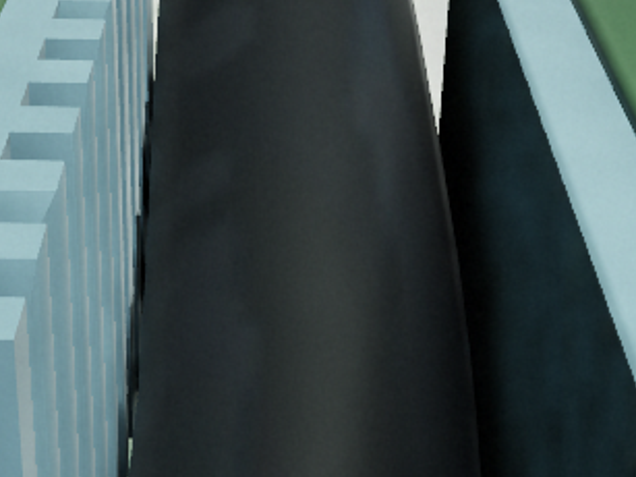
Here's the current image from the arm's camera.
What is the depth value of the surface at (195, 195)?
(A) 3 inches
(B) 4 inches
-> A
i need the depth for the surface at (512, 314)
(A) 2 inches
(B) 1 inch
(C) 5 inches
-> A
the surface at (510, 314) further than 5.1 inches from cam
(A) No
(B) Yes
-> A
